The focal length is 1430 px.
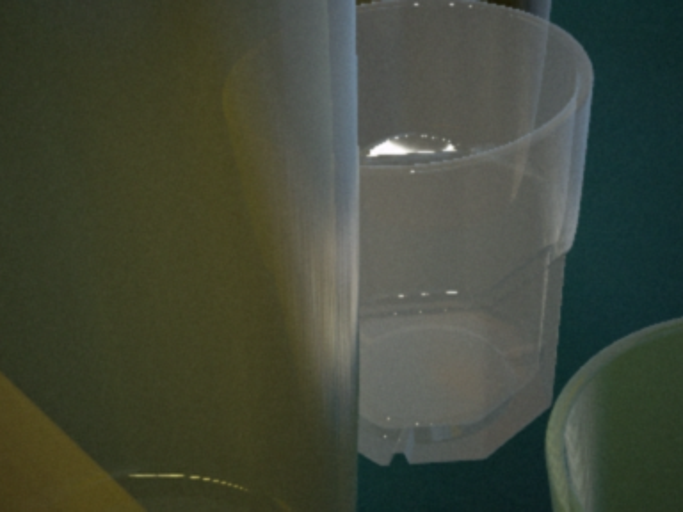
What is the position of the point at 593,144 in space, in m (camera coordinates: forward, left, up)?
(0.468, -0.082, 0.036)

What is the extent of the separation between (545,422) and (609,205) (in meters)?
0.102

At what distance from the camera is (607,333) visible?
0.386m

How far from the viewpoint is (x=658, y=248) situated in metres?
0.417

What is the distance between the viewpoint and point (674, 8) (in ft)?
1.794

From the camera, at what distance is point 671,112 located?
0.481 meters

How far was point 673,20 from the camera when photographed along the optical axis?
53.8cm

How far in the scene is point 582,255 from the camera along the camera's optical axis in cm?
41.8

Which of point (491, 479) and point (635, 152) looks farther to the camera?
point (635, 152)

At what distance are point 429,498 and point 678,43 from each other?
248 mm

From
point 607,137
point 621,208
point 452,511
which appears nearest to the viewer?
point 452,511

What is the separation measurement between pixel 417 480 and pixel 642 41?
9.54 inches

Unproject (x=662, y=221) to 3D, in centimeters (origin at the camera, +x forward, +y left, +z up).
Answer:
(42.8, -9.6, 1.0)

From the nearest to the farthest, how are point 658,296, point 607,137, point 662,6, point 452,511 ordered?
point 452,511, point 658,296, point 607,137, point 662,6

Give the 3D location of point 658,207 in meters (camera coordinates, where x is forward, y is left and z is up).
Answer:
(0.435, -0.096, 0.015)

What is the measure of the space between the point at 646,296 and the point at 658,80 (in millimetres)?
128

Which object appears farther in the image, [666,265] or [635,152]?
[635,152]

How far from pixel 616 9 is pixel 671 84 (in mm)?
64

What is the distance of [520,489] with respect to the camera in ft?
1.116

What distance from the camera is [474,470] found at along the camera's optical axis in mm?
347

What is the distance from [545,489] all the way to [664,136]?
17.1 centimetres

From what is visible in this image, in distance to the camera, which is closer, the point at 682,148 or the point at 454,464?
the point at 454,464

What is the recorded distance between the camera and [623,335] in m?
0.385
